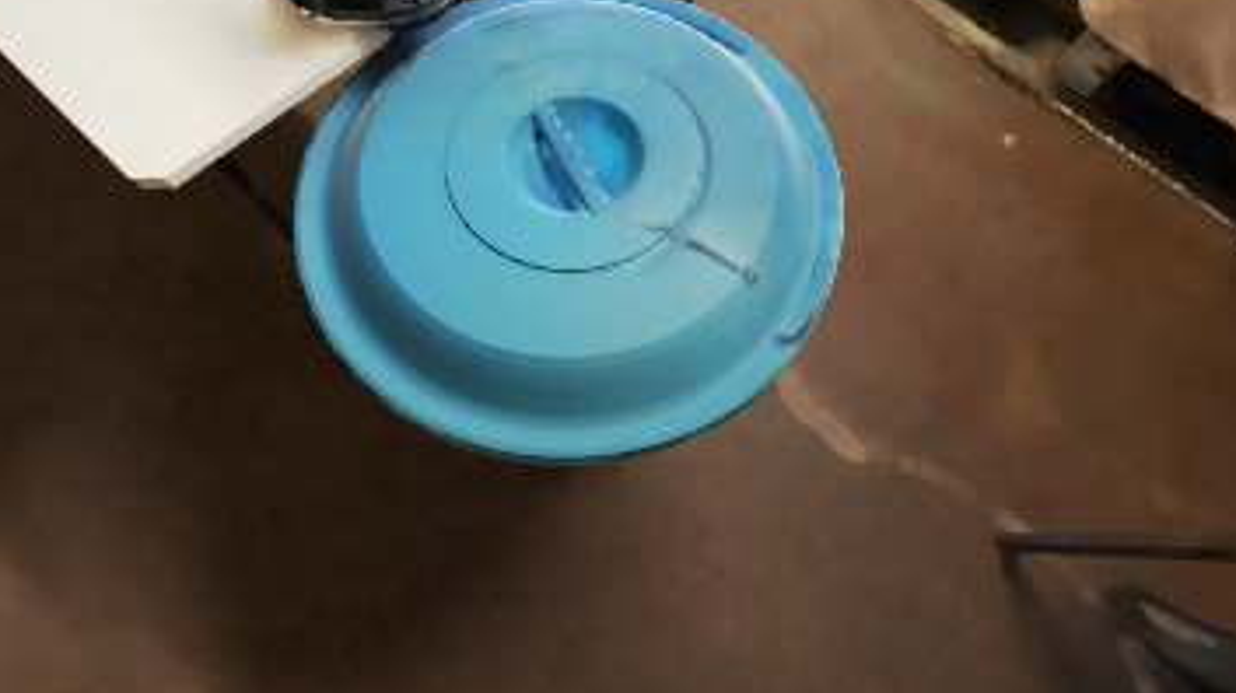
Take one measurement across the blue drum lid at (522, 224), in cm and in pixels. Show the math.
Physical span ≈ 56.6 cm
Edges: (294, 224), (842, 224)
Span in the image = 842 - 294 = 548 px
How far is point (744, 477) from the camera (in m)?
1.351
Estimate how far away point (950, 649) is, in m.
1.272
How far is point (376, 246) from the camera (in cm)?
58.8
